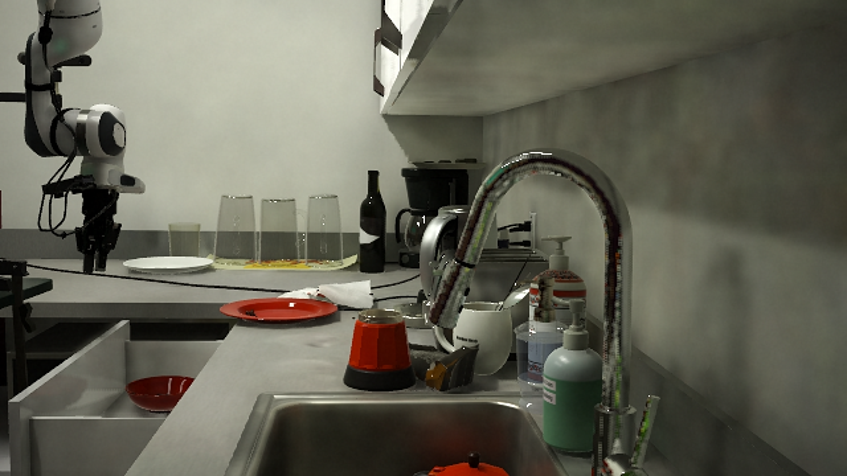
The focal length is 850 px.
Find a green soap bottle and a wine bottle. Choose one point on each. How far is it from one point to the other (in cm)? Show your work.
Green soap bottle: pixel (571, 418), depth: about 104.1 cm
Wine bottle: pixel (371, 257), depth: about 254.7 cm
Offset in the image plane: about 37.4 cm
Depth offset = 254.7 - 104.1 = 150.6 cm
Total distance = sqrt(offset in the image plane^2 + depth offset^2) = sqrt(37.4^2 + 150.6^2) = 155.2 cm
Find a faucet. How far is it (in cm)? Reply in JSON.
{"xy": [617, 452], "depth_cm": 89.1}
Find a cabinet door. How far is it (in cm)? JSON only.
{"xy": [424, 29], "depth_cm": 80.4}
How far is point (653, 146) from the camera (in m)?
1.158
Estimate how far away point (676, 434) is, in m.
1.013
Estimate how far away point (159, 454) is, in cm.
103.1
